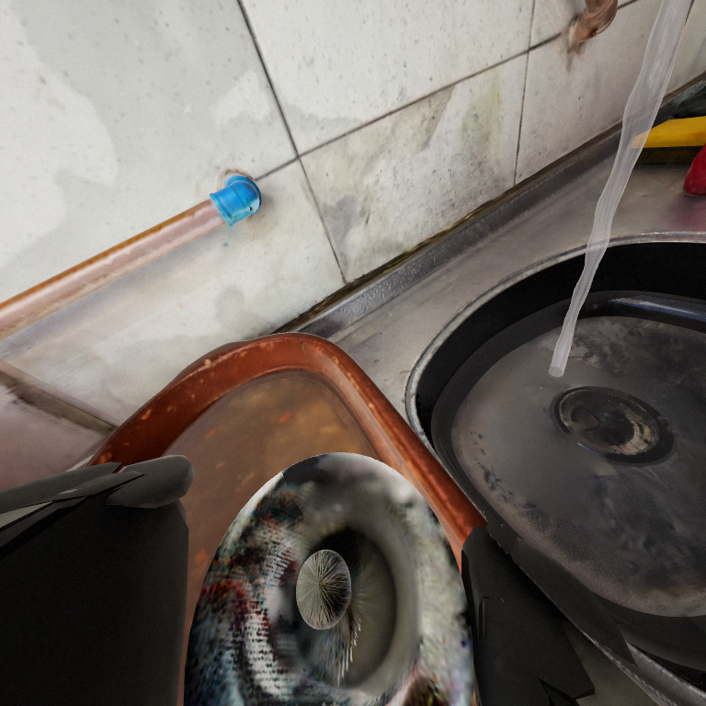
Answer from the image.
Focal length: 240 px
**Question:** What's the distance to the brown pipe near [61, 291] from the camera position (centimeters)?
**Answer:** It's about 19.4 centimeters away.

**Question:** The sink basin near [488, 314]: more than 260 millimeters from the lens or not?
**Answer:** Yes

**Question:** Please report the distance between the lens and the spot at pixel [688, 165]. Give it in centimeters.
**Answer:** Roughly 39.0 centimeters.

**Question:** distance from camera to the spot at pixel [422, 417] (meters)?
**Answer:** Depth: 0.282 meters.

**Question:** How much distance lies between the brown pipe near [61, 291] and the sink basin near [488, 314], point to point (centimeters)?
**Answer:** Looks like 46.0 centimeters.

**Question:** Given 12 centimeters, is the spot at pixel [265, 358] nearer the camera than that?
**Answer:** No

